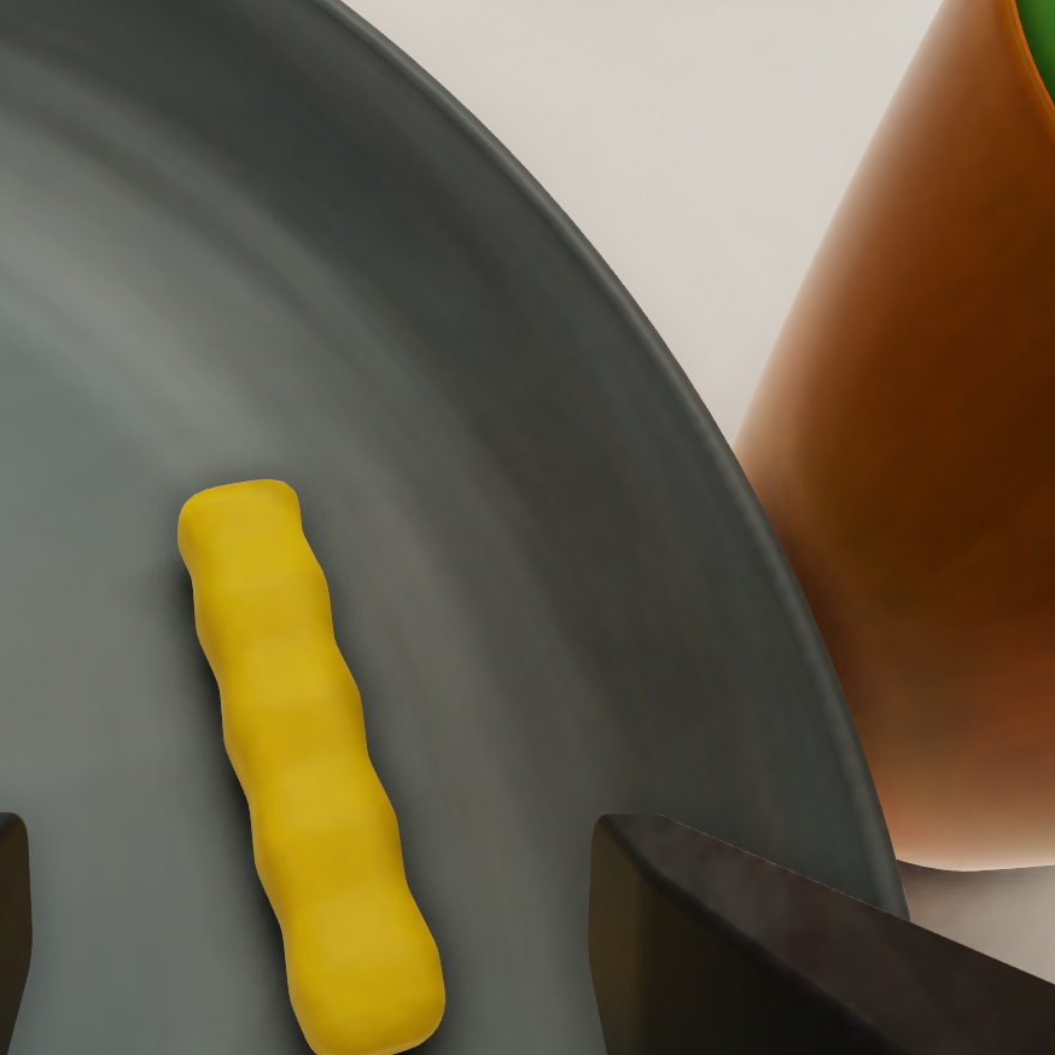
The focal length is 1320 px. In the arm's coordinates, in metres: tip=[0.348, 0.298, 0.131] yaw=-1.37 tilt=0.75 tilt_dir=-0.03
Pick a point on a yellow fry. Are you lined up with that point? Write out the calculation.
Yellow fry: pixel (378, 1006)
Spot straight below the gripper: (236, 1000)
Error right in the picture ≈ 0.010 m
Error up in the picture ≈ -0.002 m
Picture right, in the arm's axes = (cos(yaw), sin(yaw)) = (cos(-1.37), sin(-1.37)) = (0.199, -0.980)
Picture up, in the arm's axes = (-sin(yaw), cos(yaw)) = (0.980, 0.199)
Move = error right × picture right + error up × picture up = 0.010 × (0.199, -0.980) + (-0.002) × (0.980, 0.199) = (0.000, -0.010) m
Target = tip + move = (0.348, 0.298) + (0.000, -0.010) = (0.348, 0.288) m
Length of the move = √(0.000² + (-0.010)²) = 0.010 m
Lined up (within 0.02 m)? 0.010 < 0.02, so yes
